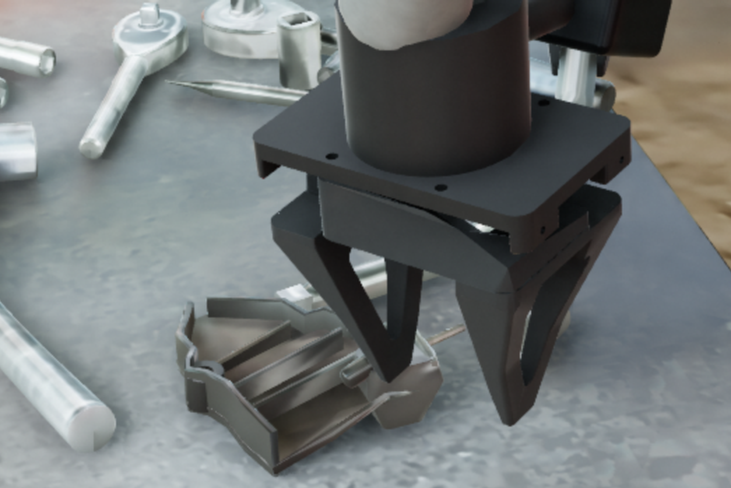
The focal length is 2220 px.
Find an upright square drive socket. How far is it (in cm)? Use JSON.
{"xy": [299, 55], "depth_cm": 117.5}
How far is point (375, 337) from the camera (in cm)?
73.8
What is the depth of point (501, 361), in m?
0.690
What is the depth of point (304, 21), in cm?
118.7
